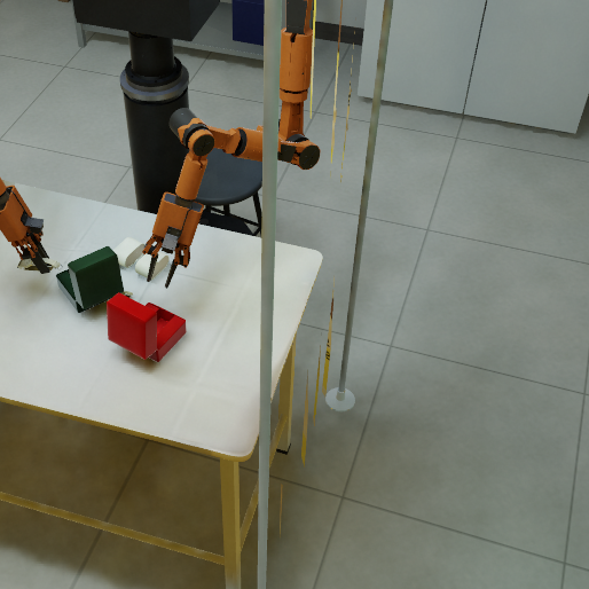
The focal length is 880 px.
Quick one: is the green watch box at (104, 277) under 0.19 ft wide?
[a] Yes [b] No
b
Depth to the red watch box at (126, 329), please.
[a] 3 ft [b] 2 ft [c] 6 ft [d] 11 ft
c
